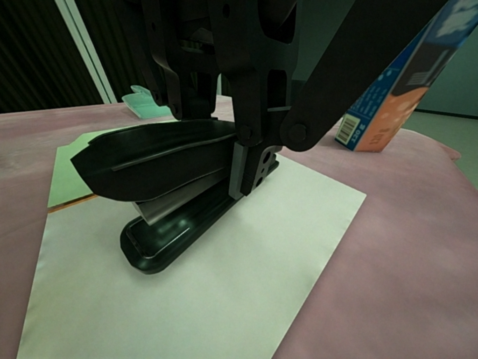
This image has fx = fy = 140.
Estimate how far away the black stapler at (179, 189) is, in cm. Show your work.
Physical size ≈ 5.6 cm
Edges: (143, 124), (204, 232)
Size in pixels = √((204 - 143)² + (232 - 124)²) = 124 px
Distance from the camera = focal length · physical size / size in pixels = 140 · 5.6 / 124 = 6.3 cm
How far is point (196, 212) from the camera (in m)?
0.08
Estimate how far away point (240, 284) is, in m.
0.07
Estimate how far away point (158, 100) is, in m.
0.08
